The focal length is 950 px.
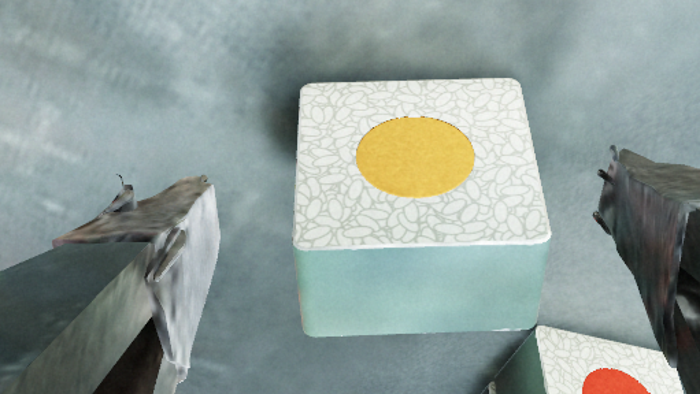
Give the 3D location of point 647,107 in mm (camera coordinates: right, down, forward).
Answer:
(52, -16, 164)

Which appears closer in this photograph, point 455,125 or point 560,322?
point 455,125

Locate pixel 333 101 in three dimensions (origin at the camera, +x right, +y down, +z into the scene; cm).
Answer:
(-0.3, -1.6, 15.5)

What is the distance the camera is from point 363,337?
212 mm

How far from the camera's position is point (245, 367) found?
220 mm

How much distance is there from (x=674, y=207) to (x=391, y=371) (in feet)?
0.383

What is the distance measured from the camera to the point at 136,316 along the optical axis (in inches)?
4.50

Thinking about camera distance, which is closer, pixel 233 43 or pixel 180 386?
pixel 233 43

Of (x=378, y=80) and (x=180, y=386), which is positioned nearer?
(x=378, y=80)

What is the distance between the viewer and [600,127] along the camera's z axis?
0.167m

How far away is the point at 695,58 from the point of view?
15.6 cm

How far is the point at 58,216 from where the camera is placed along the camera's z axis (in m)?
0.183

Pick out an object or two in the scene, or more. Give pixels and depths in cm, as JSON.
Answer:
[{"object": "teal block", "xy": [388, 216], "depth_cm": 13.7}]

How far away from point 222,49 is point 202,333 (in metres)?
0.079

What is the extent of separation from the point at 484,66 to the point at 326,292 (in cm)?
4.7

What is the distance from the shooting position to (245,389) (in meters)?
0.227

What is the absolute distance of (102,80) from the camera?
0.159 m
